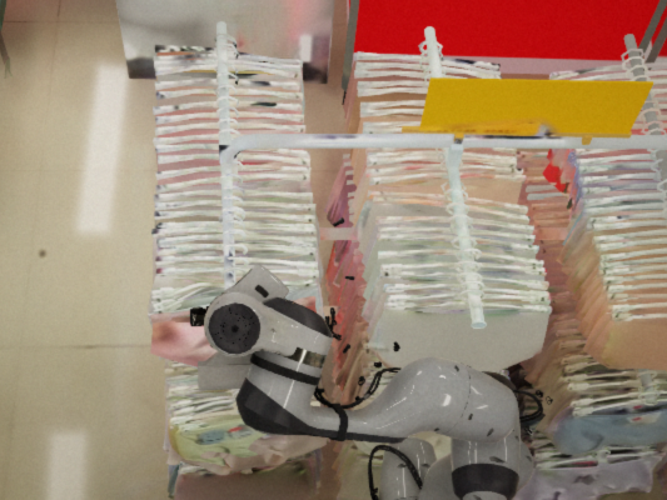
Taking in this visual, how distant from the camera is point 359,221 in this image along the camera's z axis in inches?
82.60

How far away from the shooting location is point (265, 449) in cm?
229.1

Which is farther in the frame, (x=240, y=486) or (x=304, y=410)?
(x=240, y=486)

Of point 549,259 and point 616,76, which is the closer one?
point 616,76

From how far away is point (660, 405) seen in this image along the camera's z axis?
2.23 metres

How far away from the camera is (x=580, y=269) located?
81.79 inches

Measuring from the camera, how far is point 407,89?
2.10 meters

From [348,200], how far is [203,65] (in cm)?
47.2

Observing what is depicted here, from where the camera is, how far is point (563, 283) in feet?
7.64

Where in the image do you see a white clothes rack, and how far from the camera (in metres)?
[513, 116], 1.848 metres

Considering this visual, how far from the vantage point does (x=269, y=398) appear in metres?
1.50

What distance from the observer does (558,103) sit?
1817 millimetres

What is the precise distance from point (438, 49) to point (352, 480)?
39.77 inches

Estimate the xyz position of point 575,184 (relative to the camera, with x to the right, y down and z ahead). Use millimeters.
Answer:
(463, -126, 2126)

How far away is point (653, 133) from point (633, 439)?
0.69 meters

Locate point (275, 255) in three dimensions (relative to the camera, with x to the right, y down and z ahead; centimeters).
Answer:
(-10.1, 1.0, 194.5)

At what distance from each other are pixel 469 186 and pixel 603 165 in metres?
0.25

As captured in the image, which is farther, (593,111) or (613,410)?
(613,410)
